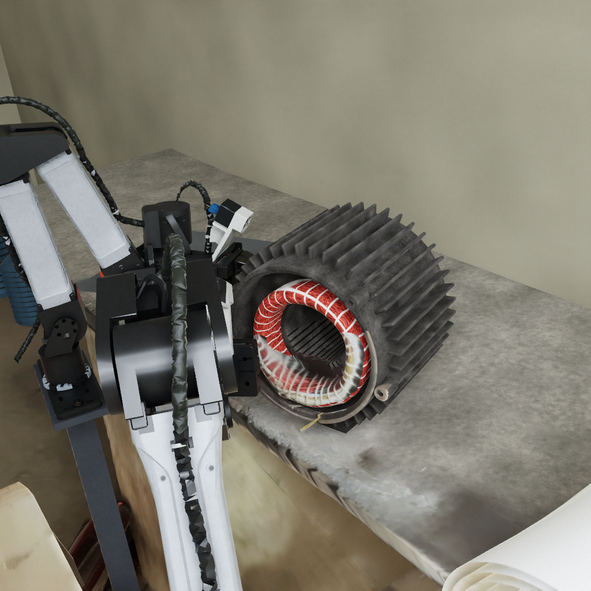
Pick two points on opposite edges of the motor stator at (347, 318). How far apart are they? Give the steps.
Real span ≈ 25.0 cm
Opposite edges: (292, 230), (396, 396)
Apparent span = sqrt((396 - 292)^2 + (396 - 230)^2) = 196 px
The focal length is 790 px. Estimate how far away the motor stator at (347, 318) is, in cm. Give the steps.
Distance from the camera = focal length * real span / apparent span = 790 * 25.0 / 196 = 100.8 cm
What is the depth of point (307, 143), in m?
1.83
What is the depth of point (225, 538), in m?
0.53
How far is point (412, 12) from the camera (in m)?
1.41
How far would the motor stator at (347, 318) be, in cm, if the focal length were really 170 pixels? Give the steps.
Distance from the camera = focal length * real span / apparent span = 170 * 25.0 / 196 = 21.7 cm
